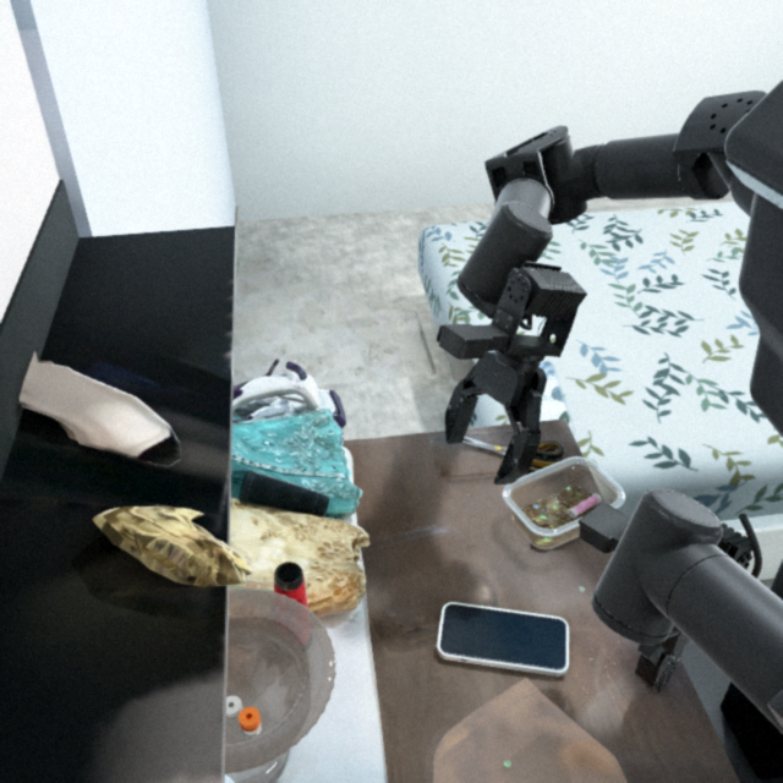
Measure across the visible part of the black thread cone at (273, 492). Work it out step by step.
Real size ≈ 11.7 cm
Edges: (241, 484), (327, 506)
Size in the image = √((327 - 241)² + (506 - 484)²) = 89 px
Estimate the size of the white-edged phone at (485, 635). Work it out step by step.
Real size ≈ 16.0 cm
Edges: (439, 629), (568, 647)
Size in the image = √((568 - 439)² + (647 - 629)²) = 130 px
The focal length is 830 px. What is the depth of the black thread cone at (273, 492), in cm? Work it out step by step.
Distance from the camera = focal length · real size / size in the image = 830 · 11.7 / 89 = 109.1 cm
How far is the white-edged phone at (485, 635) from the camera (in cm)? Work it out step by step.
Distance from the camera = focal length · real size / size in the image = 830 · 16.0 / 130 = 102.2 cm
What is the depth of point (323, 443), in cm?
120.9
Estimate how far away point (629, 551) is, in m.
0.730
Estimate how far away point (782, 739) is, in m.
1.349
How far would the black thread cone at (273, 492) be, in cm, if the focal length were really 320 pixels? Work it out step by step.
Distance from the camera = focal length · real size / size in the image = 320 · 11.7 / 89 = 42.1 cm
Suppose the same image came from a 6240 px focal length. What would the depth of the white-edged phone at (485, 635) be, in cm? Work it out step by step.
Distance from the camera = focal length · real size / size in the image = 6240 · 16.0 / 130 = 768.0 cm
